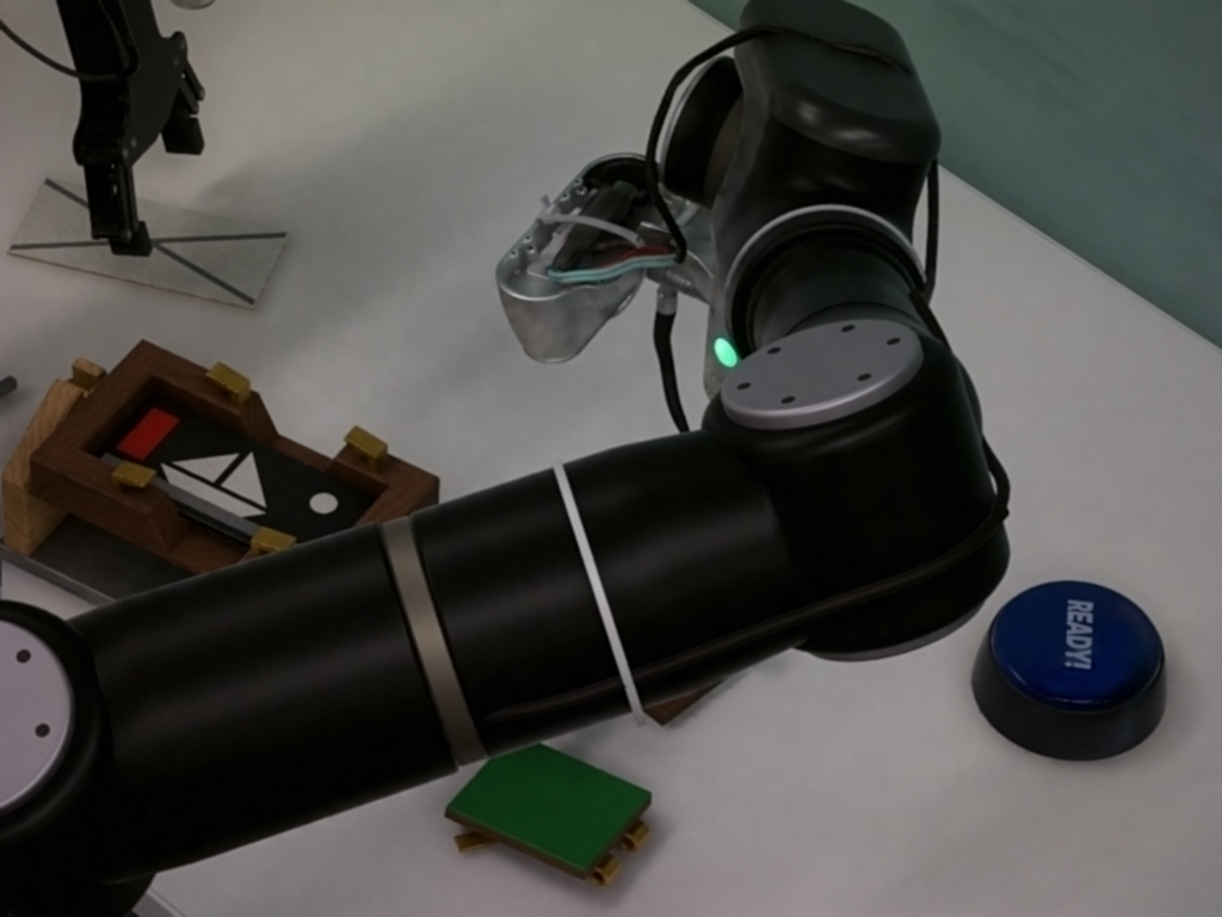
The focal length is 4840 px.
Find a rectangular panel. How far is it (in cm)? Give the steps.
Pixel: (554, 797)
Opposite edges: (462, 788), (650, 834)
Size in the image = sqrt((650 - 462)^2 + (834 - 788)^2) = 194 px
True size ≈ 8.4 cm
Depth = focal length * true size / size in the image = 4840 * 8.4 / 194 = 209.6 cm
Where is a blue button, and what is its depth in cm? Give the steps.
Pixel: (1087, 644)
Opposite edges: (971, 671), (1166, 671)
Size in the image = 1166 - 971 = 195 px
True size ≈ 8.7 cm
Depth = focal length * true size / size in the image = 4840 * 8.7 / 195 = 215.9 cm
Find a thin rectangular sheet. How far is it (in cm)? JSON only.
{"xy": [216, 275], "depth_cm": 234.0}
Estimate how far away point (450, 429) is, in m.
2.280
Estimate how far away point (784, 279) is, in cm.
167.8
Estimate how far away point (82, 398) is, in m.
2.179
